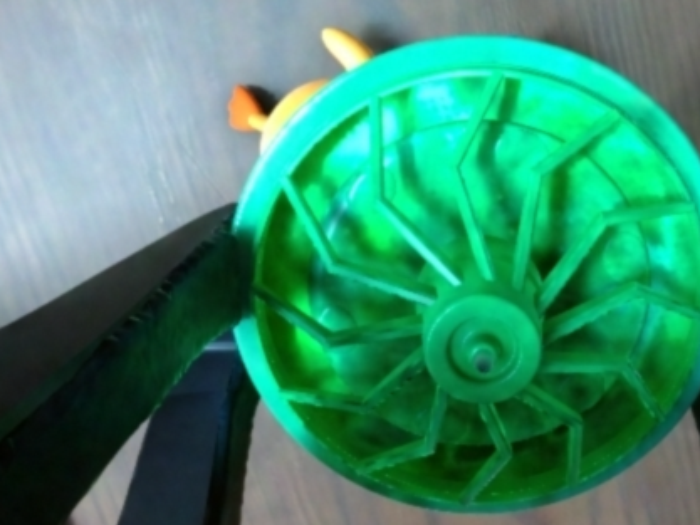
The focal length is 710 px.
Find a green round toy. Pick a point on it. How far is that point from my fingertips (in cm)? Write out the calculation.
Where the fingertips would meet: pixel (477, 240), depth ≈ 8.5 cm
Green round toy: pixel (489, 282), depth ≈ 6.0 cm
Ahead = object depth - fingertip depth = 6.0 - 8.5 = -2.5 cm
Right of the fingertips ≈ 0.0 cm
Down from the fingertips ≈ 0.2 cm
Total distance = √(ahead² + right² + down²) = √((-2.5)² + 0.0² + 0.2²) = 2.5 cm
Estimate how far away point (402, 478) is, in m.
0.076
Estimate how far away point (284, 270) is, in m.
0.073
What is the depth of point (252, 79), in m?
0.254
